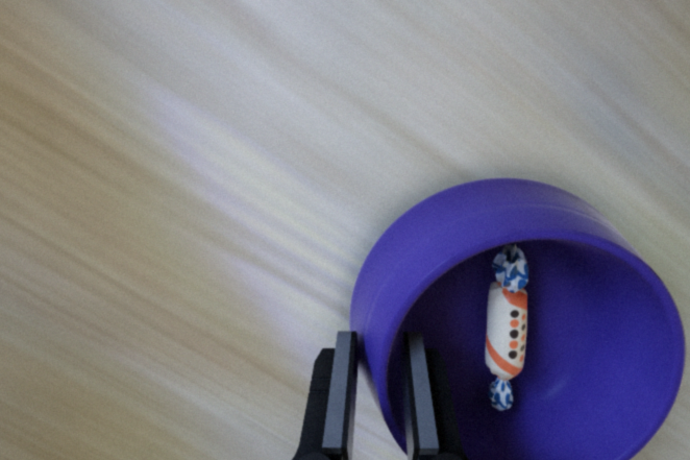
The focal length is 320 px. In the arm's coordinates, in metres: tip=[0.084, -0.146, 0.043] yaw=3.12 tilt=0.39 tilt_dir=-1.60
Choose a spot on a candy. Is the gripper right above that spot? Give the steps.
Candy: at (510, 298)
Where the gripper would land: (378, 318)
Offset right in the picture ~ 0.049 m
Offset up in the picture ~ 0.022 m
Picture right, in the arm's axes = (cos(yaw), sin(yaw)) = (cos(3.12), sin(3.12)) = (-1.000, 0.022)
Picture up, in the arm's axes = (-sin(yaw), cos(yaw)) = (-0.022, -1.000)
Move = offset right * picture right + offset up * picture up = 0.049 * (-1.000, 0.022) + 0.022 * (-0.022, -1.000) = (-0.049, -0.021) m
New position = tip + move = (0.084, -0.146) + (-0.049, -0.021) = (0.035, -0.167) m
Length of the move = sqrt((-0.049)**2 + (-0.021)**2) = 0.053 m
Lined up (within 0.02 m)? 0.053 >= 0.02, so no
